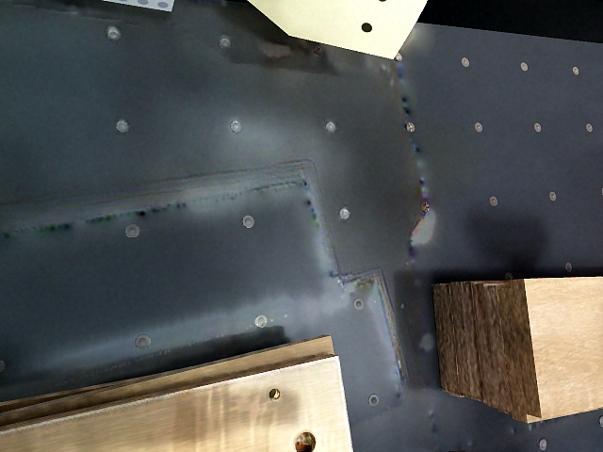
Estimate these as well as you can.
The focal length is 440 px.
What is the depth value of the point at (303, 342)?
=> approximately 0.281 m
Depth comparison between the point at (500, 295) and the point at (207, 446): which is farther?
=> the point at (500, 295)
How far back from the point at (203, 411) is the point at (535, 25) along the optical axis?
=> approximately 0.258 m
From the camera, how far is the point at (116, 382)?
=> approximately 0.266 m
